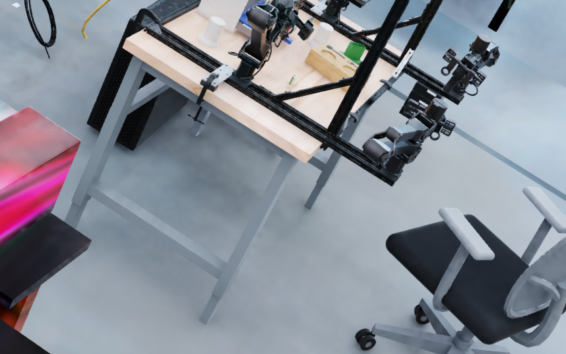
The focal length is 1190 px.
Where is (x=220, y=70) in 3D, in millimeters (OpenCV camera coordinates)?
(-214, -365, 4067)

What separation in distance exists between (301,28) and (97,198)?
0.964 metres

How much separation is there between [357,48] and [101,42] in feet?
5.281

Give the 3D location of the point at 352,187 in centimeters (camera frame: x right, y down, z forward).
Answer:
(33.0, 5.2, 562.5)

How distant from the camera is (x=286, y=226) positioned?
16.757 ft

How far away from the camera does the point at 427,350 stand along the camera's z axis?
15.157 ft

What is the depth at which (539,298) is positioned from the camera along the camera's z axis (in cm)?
432.3

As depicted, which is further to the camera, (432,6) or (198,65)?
(432,6)

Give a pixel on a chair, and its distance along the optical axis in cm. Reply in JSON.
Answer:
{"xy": [489, 282], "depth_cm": 443.4}

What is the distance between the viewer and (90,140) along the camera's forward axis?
500.3cm

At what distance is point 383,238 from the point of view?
17.620 feet

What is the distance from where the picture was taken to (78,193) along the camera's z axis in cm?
433.4

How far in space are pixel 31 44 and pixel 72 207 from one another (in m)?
1.328

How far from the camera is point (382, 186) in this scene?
5.762m

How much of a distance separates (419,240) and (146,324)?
1.071 meters

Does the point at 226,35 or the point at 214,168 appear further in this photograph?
the point at 214,168

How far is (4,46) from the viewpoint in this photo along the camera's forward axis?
209.33 inches

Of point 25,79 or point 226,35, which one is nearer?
point 226,35
